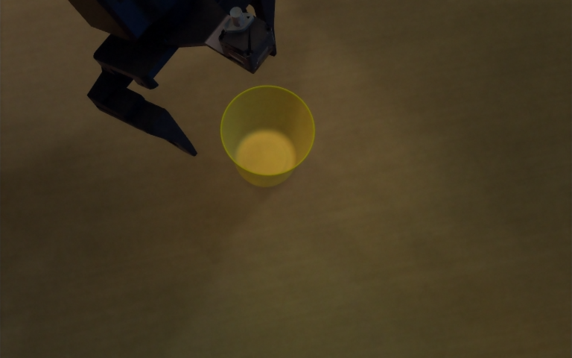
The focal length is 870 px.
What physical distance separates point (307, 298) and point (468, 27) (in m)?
0.302

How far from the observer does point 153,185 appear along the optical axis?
0.775 meters

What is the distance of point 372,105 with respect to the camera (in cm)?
80.4

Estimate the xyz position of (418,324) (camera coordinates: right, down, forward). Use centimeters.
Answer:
(11.5, 12.6, 75.5)

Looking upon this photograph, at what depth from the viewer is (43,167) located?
2.540ft

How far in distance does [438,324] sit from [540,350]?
3.58 inches

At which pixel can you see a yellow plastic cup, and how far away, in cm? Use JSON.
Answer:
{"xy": [282, 142], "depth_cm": 79.0}

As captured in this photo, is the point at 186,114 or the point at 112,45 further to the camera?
the point at 186,114

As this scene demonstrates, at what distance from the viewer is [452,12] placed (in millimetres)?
832

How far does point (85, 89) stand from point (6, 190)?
11.5 cm

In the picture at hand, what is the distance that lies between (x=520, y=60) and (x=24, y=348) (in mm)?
517

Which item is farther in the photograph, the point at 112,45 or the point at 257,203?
the point at 257,203

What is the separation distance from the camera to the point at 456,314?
75.8cm

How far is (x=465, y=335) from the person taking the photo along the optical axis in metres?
0.754

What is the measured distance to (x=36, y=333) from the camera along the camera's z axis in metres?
0.737

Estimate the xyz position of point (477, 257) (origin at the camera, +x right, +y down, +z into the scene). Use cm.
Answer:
(17.0, 7.0, 77.2)

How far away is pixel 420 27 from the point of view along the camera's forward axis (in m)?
0.827
